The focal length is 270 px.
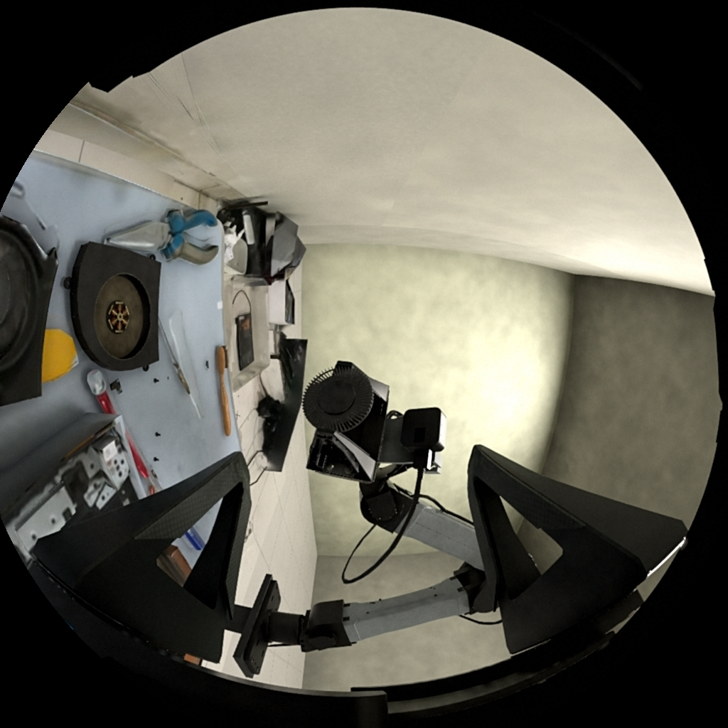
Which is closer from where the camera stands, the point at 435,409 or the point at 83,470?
the point at 83,470

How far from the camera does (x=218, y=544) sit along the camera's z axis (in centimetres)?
6.9

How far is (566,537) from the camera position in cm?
4.0

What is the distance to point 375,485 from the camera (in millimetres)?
318

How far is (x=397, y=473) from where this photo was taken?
0.34 metres

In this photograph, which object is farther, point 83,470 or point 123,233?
point 123,233

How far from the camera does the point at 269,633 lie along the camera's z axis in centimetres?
26.2

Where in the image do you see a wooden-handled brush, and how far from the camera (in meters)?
[223,364], 0.307 meters

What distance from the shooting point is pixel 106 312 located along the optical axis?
0.12 meters

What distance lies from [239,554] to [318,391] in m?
0.16

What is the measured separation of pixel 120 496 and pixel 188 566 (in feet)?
0.29

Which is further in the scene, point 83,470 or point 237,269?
point 237,269

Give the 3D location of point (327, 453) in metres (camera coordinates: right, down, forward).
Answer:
(-0.034, 0.084, 0.244)

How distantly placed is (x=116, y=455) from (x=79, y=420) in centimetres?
3.9

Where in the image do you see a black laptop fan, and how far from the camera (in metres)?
(106,279), 0.114 metres

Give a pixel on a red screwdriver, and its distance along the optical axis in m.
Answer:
(97, 381), 0.112 m

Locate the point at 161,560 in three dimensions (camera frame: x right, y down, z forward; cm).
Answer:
(-15.8, 15.3, 12.9)

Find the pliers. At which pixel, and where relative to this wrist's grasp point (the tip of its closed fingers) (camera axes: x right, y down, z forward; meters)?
[173, 246], offset (-0.165, -0.142, 0.088)

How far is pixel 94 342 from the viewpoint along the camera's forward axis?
0.11 metres

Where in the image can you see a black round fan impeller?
[328, 407]

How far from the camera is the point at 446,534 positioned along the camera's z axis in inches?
12.64

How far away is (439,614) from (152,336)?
51.6 cm
